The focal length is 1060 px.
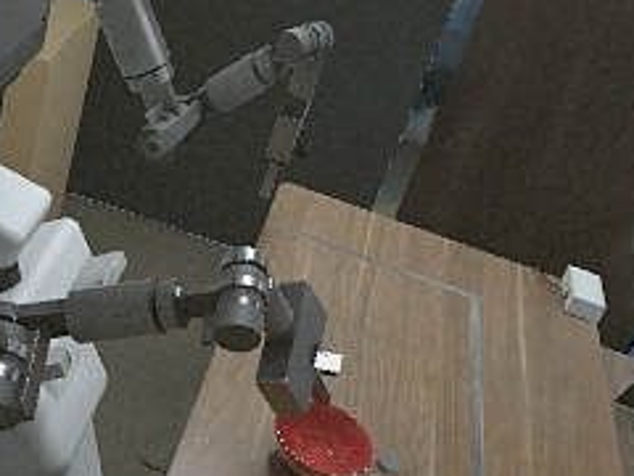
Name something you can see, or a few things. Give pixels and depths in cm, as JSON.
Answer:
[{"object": "red bowl", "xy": [305, 445], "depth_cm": 163.8}]

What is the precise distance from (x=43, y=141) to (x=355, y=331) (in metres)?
1.445

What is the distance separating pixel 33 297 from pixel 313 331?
554mm

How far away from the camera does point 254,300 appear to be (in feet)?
4.068

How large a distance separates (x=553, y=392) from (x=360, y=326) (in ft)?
1.250

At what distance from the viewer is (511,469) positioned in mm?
1769

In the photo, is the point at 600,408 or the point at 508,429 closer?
the point at 508,429

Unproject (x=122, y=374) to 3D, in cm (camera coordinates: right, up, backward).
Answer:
(-56.3, -39.4, -304.0)

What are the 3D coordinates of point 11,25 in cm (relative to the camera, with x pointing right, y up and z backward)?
(-41.2, 28.7, -144.2)

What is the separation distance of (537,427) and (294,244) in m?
0.613

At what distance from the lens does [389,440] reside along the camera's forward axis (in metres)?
1.731

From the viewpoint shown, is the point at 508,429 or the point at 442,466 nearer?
the point at 442,466

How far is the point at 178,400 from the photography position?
301.8 centimetres

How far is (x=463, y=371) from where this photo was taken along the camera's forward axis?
197.9cm

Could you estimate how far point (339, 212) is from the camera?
7.778ft

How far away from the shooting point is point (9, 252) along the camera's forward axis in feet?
5.359

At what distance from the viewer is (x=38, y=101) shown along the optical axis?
2902 millimetres
